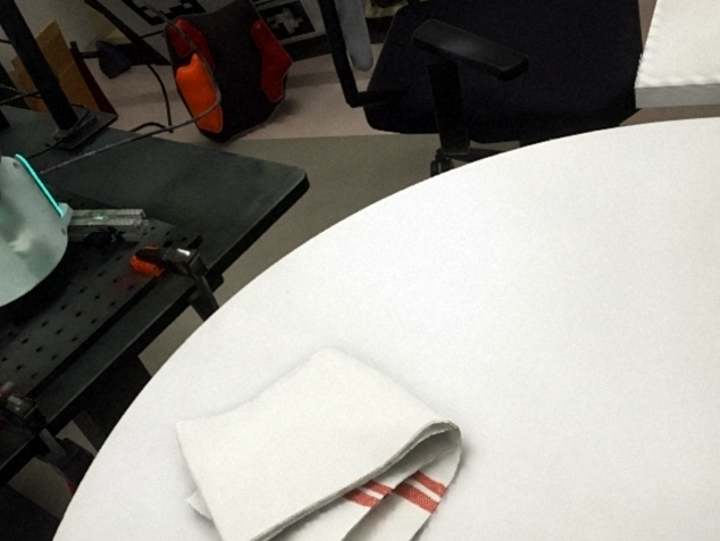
Looking at this photo, what's the depth of the surface at (115,189)? (Unit: meters)

1.012 meters

For this photo, is the desk chair at (519,64) or the white towel at (336,458) closer to the camera?

the white towel

Order the surface at (438,48) and the surface at (717,519) by distance to the camera: which is closest?

the surface at (717,519)

Estimate depth: the surface at (661,500). (Unit: meters)

0.548 meters

How big is the depth gap between the surface at (289,448) and the surface at (602,533)? (Unit: meters)

0.082 meters

Compute the depth of the surface at (411,477) in camera coordinates. (Unit: meters)

0.604 meters

